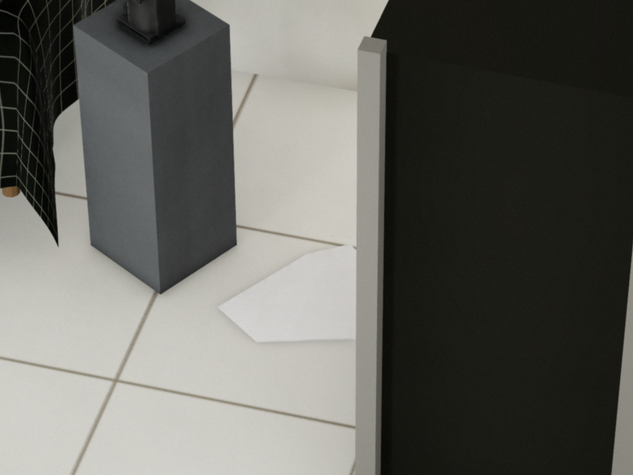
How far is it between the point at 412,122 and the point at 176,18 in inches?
23.68

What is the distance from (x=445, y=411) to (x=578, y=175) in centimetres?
42.2

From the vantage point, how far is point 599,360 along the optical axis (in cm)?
315.7

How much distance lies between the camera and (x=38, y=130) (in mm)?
3620

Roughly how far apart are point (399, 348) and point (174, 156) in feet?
1.629

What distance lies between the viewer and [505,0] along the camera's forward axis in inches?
119.20

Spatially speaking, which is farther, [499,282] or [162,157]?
[162,157]

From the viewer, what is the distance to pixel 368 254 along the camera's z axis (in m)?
3.126

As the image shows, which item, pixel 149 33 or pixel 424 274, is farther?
pixel 149 33

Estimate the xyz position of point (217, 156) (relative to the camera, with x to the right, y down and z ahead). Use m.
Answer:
(-0.129, -0.106, 3.648)

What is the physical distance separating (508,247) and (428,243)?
93mm

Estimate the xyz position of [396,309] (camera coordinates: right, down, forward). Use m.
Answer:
(0.092, 0.083, 3.202)

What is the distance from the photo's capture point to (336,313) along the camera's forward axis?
3.677 metres

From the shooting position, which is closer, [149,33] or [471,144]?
[471,144]

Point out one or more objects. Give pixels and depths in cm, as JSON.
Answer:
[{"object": "white card", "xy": [325, 279], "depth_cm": 372.6}]

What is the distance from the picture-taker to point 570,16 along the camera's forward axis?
9.861ft

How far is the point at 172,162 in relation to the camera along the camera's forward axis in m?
3.583

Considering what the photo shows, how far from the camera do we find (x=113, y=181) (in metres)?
3.650
